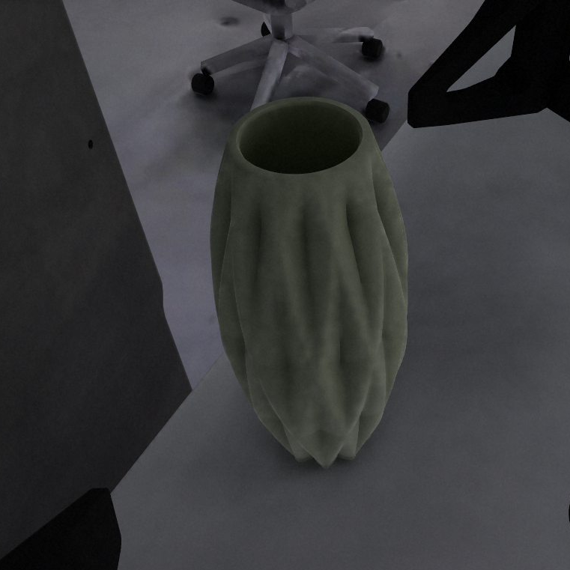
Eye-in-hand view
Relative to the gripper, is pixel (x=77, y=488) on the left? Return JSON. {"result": true}
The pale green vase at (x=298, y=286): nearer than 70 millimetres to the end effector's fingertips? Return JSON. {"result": true}
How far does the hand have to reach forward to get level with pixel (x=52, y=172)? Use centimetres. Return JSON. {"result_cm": 16.7}
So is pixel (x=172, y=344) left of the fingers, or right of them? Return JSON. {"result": "left"}
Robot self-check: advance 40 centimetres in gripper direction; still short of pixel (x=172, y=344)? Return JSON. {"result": false}
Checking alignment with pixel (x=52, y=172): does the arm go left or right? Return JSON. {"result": "left"}
